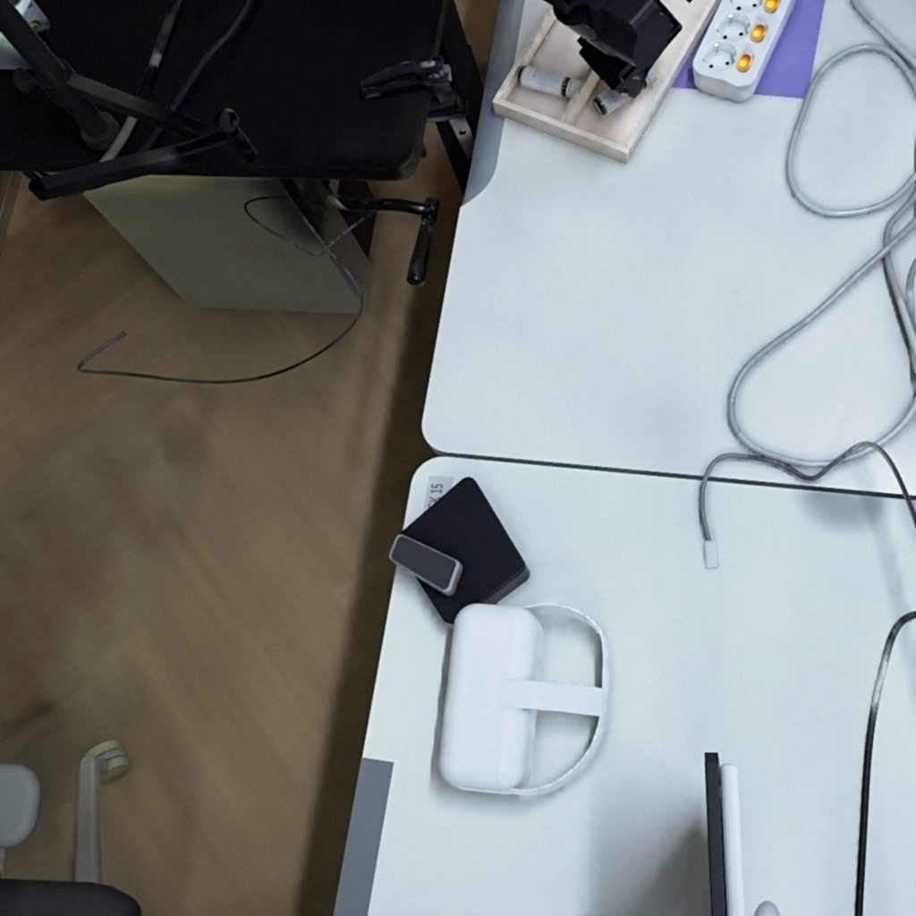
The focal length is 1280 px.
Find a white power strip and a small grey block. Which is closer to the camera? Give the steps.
White power strip: pixel (736, 29), depth: about 151.5 cm
Small grey block: pixel (409, 549), depth: about 135.4 cm
Compare the depths: 135.4 < 151.5
Closer: small grey block
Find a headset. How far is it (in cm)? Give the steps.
Location: (503, 738)
Edge pixels: (516, 794), (537, 603)
Span in the image = sqrt((537 - 516)^2 + (794 - 603)^2) = 192 px
Real span: about 19.0 cm
Depth = focal length * real span / span in the image = 1280 * 19.0 / 192 = 126.7 cm
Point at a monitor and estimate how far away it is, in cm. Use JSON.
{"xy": [733, 885], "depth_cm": 82.0}
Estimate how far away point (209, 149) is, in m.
1.40
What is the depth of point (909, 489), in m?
1.33
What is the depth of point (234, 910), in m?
2.05
